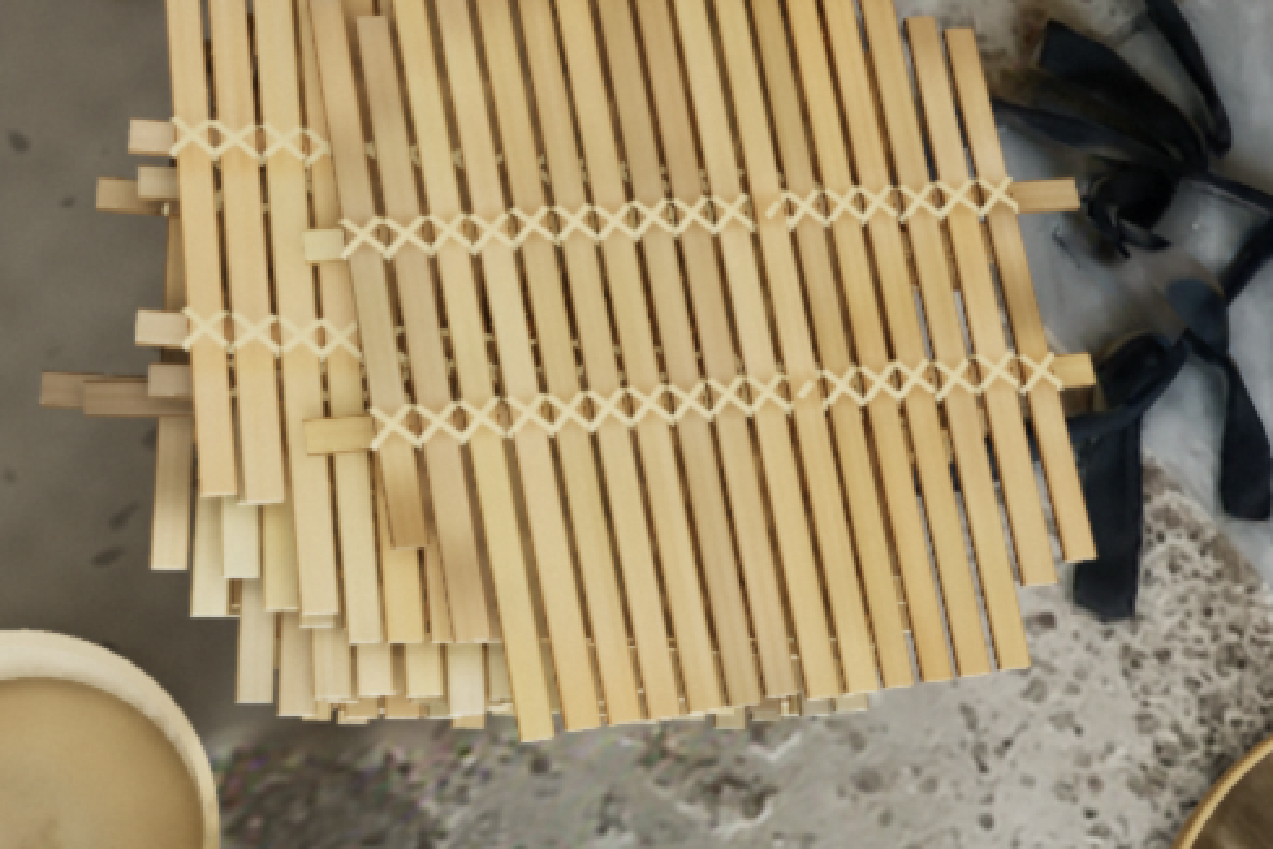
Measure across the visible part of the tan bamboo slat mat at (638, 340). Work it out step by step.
Actual size ~ 28.3 cm
Edges: (362, 349), (1043, 329)
Size in pixels = sqrt((1043 - 362)**2 + (349 - 329)**2) = 681 px
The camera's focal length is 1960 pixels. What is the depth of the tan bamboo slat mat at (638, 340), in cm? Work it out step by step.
Depth = focal length * actual size / size in pixels = 1960 * 28.3 / 681 = 81.5 cm
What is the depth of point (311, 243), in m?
0.764
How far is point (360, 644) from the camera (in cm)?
73.6
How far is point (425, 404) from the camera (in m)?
0.749
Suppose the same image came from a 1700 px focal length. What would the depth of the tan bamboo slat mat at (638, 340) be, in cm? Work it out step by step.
Depth = focal length * actual size / size in pixels = 1700 * 28.3 / 681 = 70.6 cm
